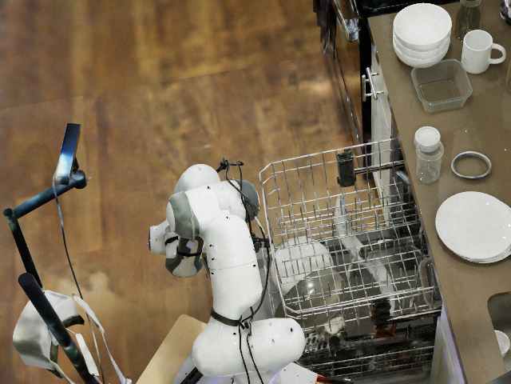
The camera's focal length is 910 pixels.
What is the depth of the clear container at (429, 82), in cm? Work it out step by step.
Physical size ≈ 14.9 cm
Edge pixels: (416, 91), (469, 80)
Size in the image = sqrt((469 - 416)^2 + (91 - 80)^2) = 54 px
Depth = focal length * physical size / size in the image = 910 * 14.9 / 54 = 251.1 cm
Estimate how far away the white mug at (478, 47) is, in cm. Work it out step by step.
Physical size ≈ 11.7 cm
Edge pixels: (470, 31), (488, 66)
Size in the image = sqrt((488 - 470)^2 + (66 - 31)^2) = 39 px
Depth = focal length * physical size / size in the image = 910 * 11.7 / 39 = 273.0 cm
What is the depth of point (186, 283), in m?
3.416
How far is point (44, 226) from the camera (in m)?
3.627
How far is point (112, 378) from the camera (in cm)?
323.6
